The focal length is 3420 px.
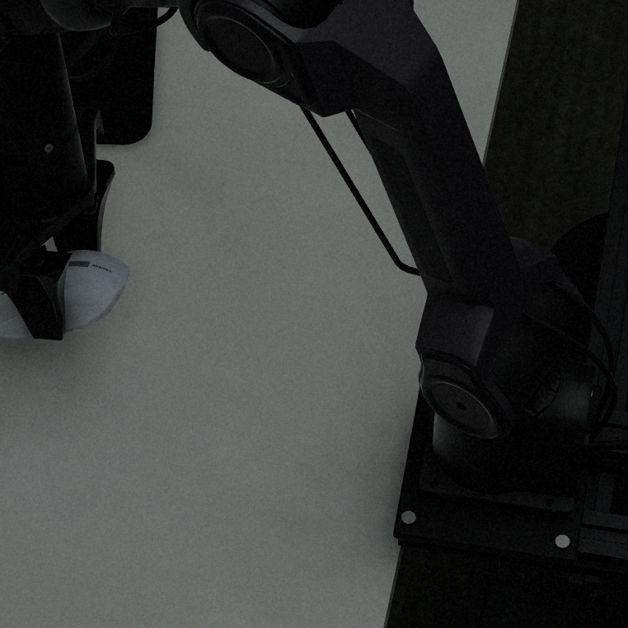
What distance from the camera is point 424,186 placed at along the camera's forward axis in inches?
72.71

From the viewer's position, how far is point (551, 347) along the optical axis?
6.444ft

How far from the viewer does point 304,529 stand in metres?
2.126

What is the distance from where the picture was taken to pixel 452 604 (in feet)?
9.612

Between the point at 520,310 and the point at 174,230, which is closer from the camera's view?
the point at 520,310

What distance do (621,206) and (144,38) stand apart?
0.345m

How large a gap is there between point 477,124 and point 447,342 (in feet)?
1.265

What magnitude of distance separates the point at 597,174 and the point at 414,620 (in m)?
0.487

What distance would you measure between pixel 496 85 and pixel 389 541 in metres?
0.351

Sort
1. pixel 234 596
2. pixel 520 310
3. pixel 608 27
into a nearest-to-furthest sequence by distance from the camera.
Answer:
pixel 520 310 < pixel 234 596 < pixel 608 27

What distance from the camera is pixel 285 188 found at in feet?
7.396

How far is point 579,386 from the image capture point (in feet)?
6.584

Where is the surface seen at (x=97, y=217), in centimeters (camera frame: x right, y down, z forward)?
(-13.4, -6.0, 212.7)

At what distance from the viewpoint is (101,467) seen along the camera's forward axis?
84.56 inches

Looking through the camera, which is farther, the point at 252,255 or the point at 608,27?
the point at 608,27

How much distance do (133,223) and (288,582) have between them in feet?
0.918

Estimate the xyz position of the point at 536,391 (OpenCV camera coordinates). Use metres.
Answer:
(0.129, 0.045, 1.990)

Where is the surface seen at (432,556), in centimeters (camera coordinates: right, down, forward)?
(10.2, 21.0, 295.3)

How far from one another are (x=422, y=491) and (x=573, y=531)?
0.311ft

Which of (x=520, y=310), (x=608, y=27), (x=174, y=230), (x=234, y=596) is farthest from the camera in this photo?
(x=608, y=27)

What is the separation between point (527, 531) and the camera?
2069mm

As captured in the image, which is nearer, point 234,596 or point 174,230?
point 234,596

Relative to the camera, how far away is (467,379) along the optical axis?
1.927 meters
